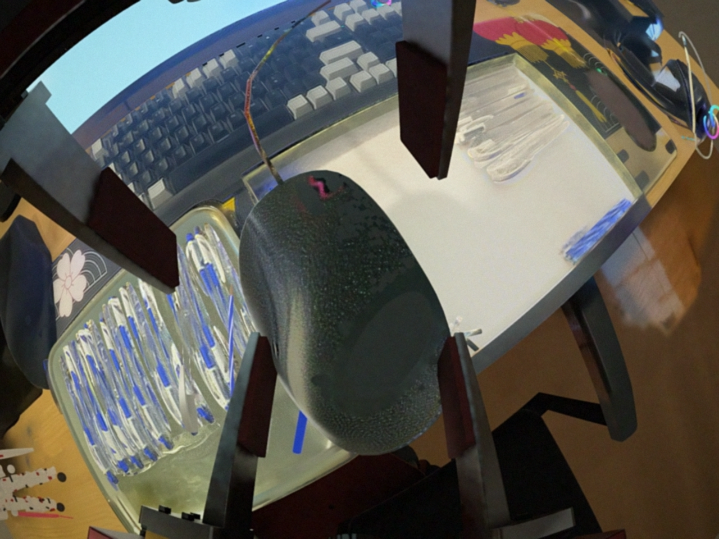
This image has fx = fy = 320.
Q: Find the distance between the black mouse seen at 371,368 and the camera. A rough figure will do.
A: 11 cm
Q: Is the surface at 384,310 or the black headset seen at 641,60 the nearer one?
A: the surface at 384,310
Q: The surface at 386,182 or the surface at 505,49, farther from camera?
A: the surface at 505,49
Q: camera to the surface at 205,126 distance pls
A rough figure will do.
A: 23 cm
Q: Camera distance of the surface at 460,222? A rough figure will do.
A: 23 cm
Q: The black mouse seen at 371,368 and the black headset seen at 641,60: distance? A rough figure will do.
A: 56 cm
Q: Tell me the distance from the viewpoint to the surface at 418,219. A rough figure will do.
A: 23 cm
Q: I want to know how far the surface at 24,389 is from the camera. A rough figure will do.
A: 19 cm
